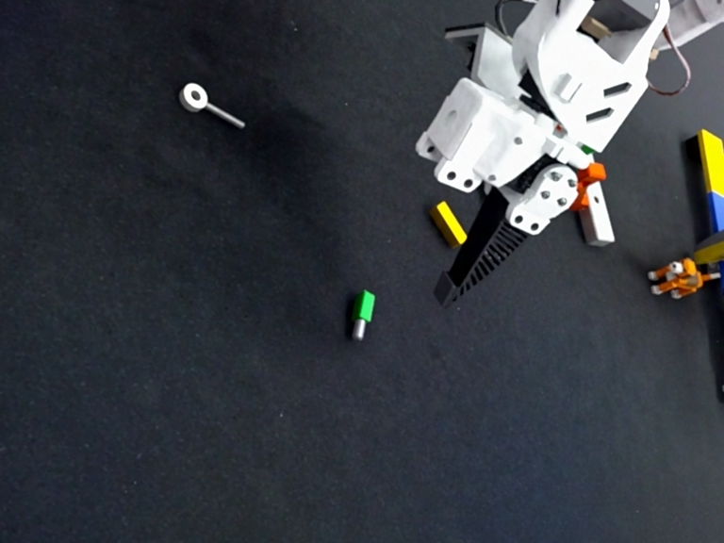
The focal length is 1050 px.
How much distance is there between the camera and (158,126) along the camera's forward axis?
1.675 ft

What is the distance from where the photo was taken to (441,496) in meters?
0.546

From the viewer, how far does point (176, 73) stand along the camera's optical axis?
1.738 ft

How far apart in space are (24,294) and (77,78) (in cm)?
11.3

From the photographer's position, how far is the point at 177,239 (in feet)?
1.623

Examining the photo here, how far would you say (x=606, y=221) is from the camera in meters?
0.715

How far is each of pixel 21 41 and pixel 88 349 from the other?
14.6cm

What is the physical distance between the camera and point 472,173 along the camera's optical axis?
0.479 meters

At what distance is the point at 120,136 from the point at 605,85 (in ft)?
0.741

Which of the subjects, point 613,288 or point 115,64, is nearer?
point 115,64

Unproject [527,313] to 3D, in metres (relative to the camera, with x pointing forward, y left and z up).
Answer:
(0.644, -0.101, -0.026)

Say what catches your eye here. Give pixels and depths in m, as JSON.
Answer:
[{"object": "bar", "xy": [597, 217], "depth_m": 0.709}, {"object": "green peg", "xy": [360, 313], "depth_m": 0.543}, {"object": "ring pin", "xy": [186, 96], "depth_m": 0.521}, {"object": "yellow block", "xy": [444, 223], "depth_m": 0.613}, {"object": "dog", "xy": [684, 269], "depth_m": 0.717}]

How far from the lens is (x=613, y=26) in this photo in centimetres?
48.2

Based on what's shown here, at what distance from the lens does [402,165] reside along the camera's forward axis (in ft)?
2.023

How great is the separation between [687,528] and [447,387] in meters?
0.214

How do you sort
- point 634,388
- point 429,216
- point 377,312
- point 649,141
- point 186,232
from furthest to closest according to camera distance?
point 649,141 > point 634,388 > point 429,216 > point 377,312 > point 186,232

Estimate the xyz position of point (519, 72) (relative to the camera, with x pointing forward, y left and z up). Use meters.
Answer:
(0.489, -0.073, 0.093)

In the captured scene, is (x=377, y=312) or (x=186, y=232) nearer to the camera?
(x=186, y=232)
